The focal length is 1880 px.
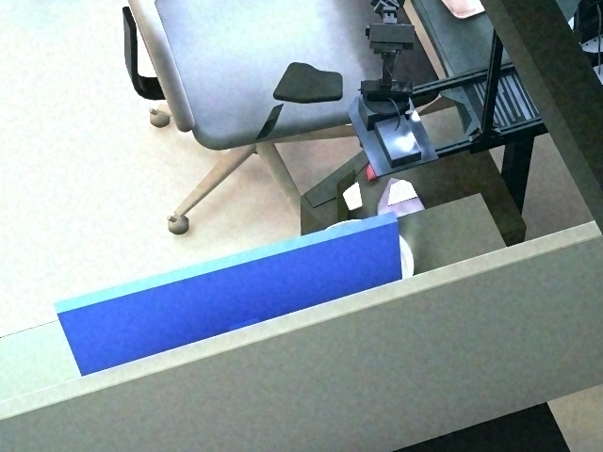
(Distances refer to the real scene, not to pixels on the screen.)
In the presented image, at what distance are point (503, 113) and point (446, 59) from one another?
20.3 centimetres

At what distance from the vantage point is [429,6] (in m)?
4.535

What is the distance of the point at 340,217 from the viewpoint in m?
4.403

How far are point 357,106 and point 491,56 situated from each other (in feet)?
1.339

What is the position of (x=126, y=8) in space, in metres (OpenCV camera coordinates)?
(-0.422, -0.525, 4.542)

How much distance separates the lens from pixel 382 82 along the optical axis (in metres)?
4.179

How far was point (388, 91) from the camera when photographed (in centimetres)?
422.5

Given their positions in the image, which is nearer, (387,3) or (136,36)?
(387,3)

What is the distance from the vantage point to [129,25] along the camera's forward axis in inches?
177.68

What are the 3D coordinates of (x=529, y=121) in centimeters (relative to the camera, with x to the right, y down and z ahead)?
(52.5, -23.9, 432.0)

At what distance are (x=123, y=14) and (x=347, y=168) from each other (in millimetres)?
656

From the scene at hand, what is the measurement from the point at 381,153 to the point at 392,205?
20.0cm

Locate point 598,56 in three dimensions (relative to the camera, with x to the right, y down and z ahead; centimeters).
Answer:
(68.2, -38.8, 431.5)

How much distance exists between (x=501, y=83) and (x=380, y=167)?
1.282 ft

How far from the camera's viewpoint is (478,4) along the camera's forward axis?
4.534 meters

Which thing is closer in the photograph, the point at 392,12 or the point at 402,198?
the point at 392,12

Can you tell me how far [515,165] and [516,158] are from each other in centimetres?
2.7

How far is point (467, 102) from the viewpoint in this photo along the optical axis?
4.373m

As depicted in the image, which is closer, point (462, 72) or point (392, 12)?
point (392, 12)

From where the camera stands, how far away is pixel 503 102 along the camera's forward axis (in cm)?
437.5

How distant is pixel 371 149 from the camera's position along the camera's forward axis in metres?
4.270
